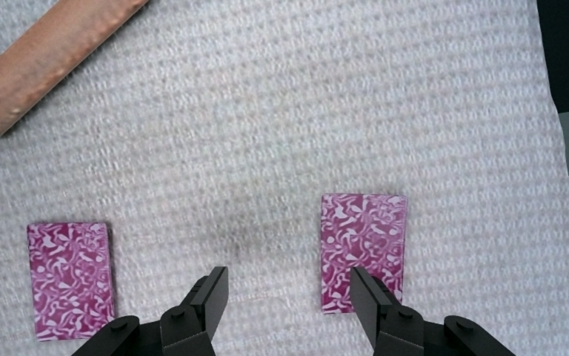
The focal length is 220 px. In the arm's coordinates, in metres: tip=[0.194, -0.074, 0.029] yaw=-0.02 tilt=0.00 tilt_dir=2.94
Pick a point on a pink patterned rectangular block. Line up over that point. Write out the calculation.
Pink patterned rectangular block: pixel (63, 291)
Spot straight below the gripper: (288, 259)
Error right in the image ≈ -0.163 m
Error up in the image ≈ -0.023 m
Image right, in the arm's axes = (cos(yaw), sin(yaw)) = (cos(-0.02), sin(-0.02)) = (1.000, -0.020)
Image up, in the arm's axes = (-sin(yaw), cos(yaw)) = (0.020, 1.000)
Move = error right · image right + error up · image up = -0.163 · (1.000, -0.020) + (-0.023) · (0.020, 1.000) = (-0.163, -0.020) m
Goal = tip + move = (0.194, -0.074) + (-0.163, -0.020) = (0.031, -0.094) m
Length of the move = √((-0.163)² + (-0.020)²) = 0.164 m
Lined up before moving (within 0.02 m)? 0.164 ≥ 0.02, so no
